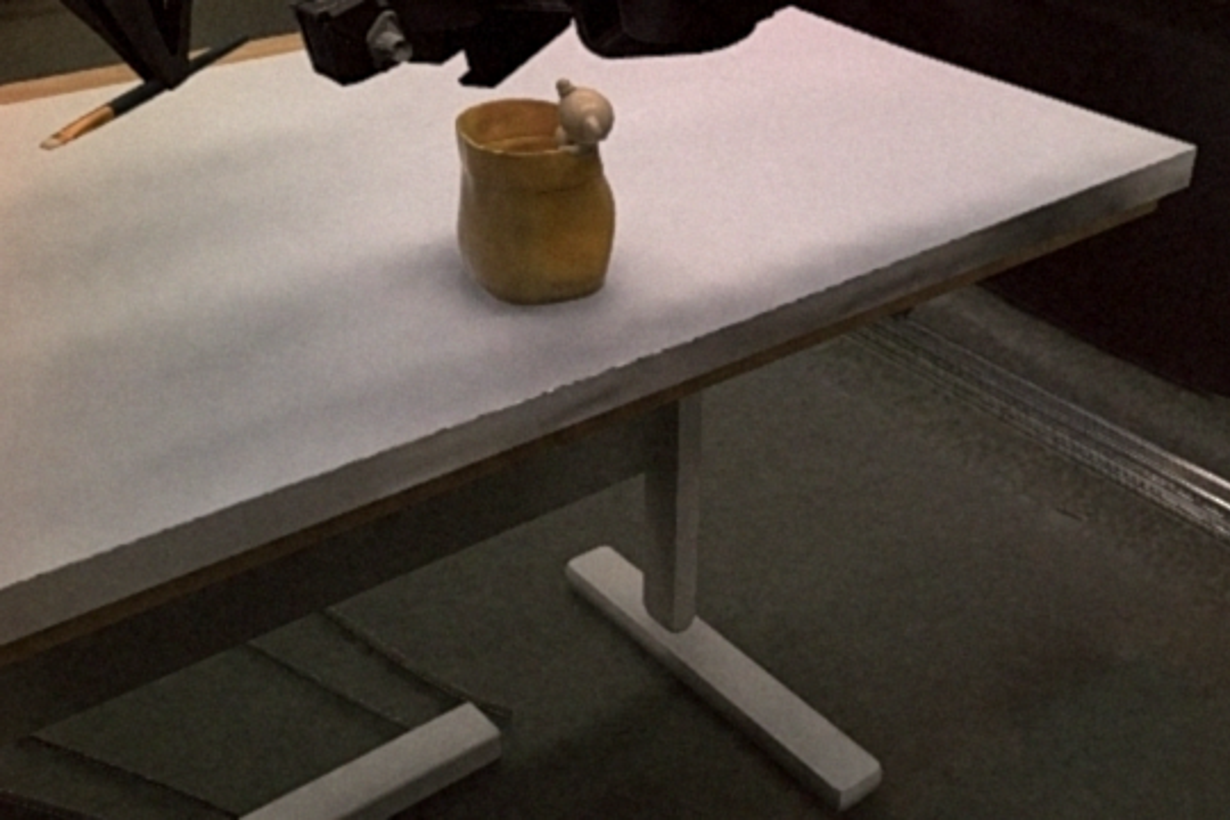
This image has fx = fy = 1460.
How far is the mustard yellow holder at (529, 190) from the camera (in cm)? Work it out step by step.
Actual span ≈ 7.4 cm
Edge pixels: (460, 191), (612, 191)
Apparent span = 612 - 460 = 152 px
Distance from the camera = focal length * actual span / apparent span = 1460 * 7.4 / 152 = 71.1 cm
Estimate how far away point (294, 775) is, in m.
1.363
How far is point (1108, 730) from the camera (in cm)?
145.8
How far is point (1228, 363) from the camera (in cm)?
201.2
